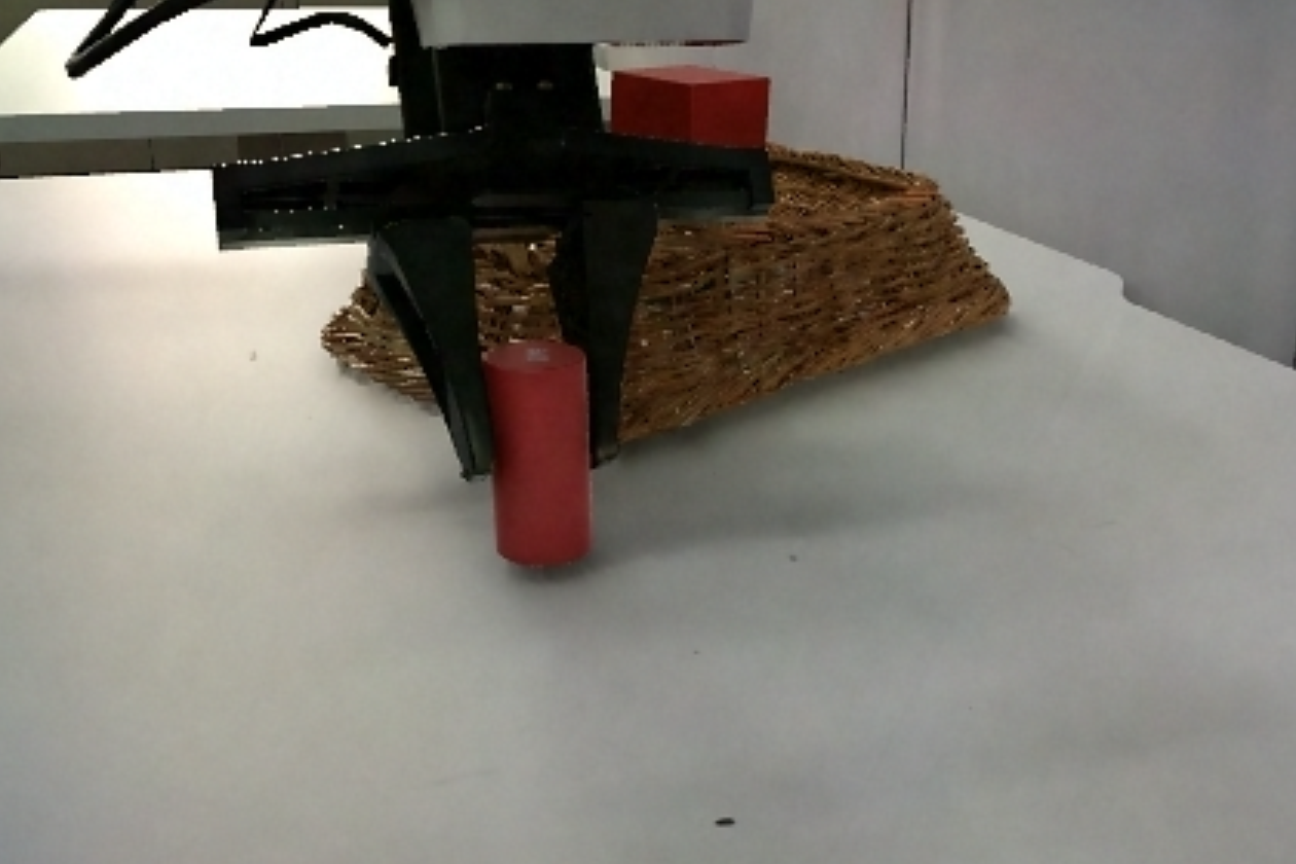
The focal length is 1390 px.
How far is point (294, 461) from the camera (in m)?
0.490
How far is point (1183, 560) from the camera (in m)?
0.423
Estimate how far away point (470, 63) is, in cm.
38.8
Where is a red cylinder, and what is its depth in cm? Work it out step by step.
Pixel: (532, 430)
Edges: (534, 342), (546, 564)
Size in pixels = √((546 - 534)² + (564 - 342)²) = 222 px
True size ≈ 6.4 cm
Depth = focal length × true size / size in pixels = 1390 × 6.4 / 222 = 40.1 cm
